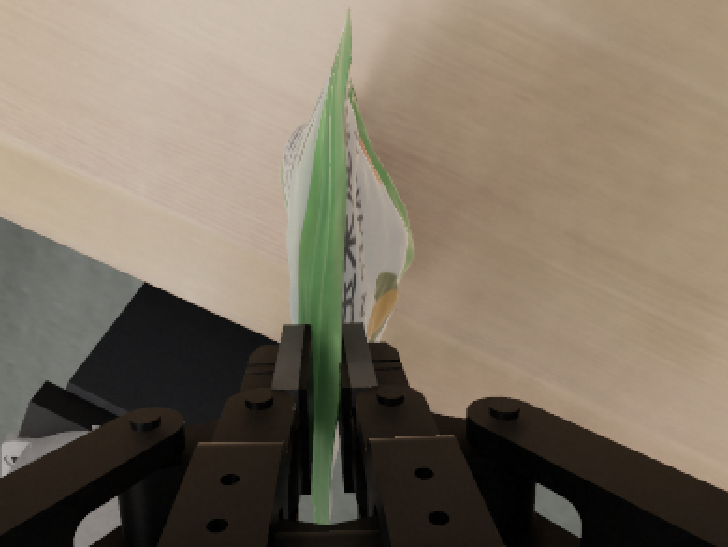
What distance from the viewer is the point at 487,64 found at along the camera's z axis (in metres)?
0.316

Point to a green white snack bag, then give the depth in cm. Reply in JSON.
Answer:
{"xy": [334, 240], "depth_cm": 14.1}

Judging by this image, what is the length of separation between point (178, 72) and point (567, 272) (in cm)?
23.4

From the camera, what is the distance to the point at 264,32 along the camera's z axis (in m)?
0.323

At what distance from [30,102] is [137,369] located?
23.4 centimetres

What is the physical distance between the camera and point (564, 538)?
112 mm

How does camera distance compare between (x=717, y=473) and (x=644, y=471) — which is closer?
(x=644, y=471)

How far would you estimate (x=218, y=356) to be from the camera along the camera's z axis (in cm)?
57.2

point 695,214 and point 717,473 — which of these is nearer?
point 695,214

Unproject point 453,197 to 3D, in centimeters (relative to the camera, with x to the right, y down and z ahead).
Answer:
(4.7, -4.0, 35.6)

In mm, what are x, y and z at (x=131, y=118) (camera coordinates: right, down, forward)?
(-127, -85, 358)

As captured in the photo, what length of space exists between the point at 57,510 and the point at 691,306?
356 mm

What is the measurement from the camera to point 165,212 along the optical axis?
0.388m

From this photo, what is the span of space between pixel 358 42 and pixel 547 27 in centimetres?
8.7

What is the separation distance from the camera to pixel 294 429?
0.378ft

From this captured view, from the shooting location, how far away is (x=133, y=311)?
562 millimetres

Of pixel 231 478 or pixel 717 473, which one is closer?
pixel 231 478

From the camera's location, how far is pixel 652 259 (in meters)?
0.359
